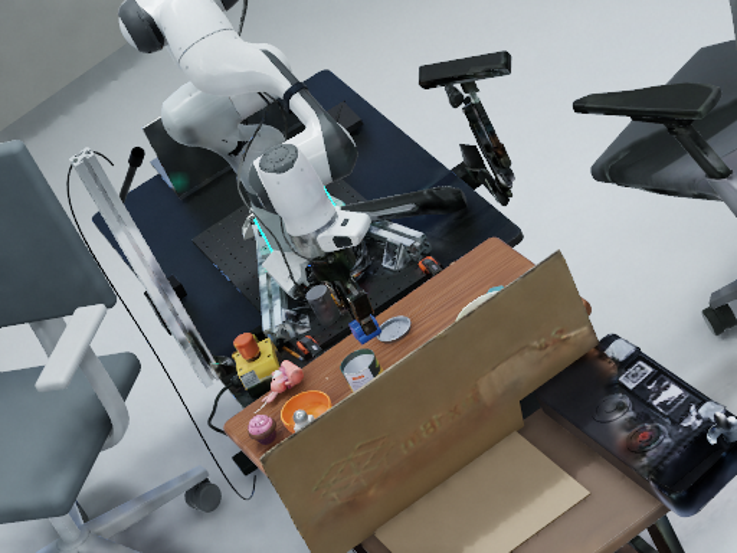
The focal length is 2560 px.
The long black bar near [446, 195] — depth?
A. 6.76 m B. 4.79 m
B
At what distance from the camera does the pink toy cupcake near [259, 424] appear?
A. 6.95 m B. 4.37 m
B
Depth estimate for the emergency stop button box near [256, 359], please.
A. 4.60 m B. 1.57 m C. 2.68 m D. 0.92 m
A
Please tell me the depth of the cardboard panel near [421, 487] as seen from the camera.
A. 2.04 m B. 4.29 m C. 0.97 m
B
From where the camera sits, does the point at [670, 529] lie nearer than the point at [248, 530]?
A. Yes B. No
A
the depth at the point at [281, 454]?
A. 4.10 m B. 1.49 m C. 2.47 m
A
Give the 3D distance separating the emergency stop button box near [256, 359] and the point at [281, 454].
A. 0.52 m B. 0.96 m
A
